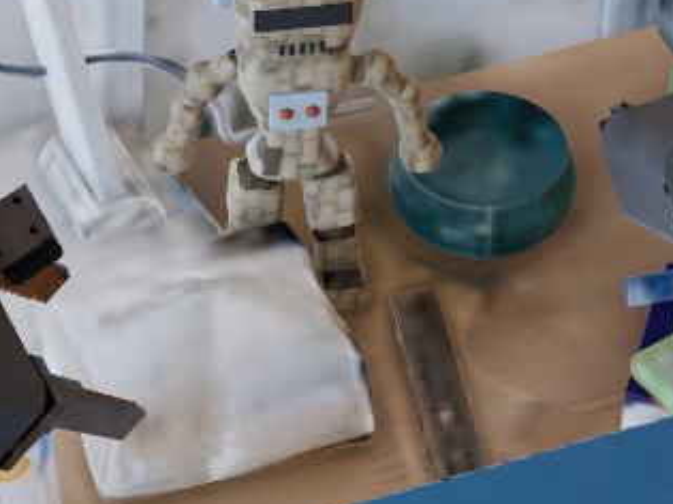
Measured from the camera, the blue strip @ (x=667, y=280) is 194 centimetres away.
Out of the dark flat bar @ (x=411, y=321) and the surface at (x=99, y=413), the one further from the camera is the dark flat bar @ (x=411, y=321).
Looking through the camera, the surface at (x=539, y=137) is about 200 centimetres away.
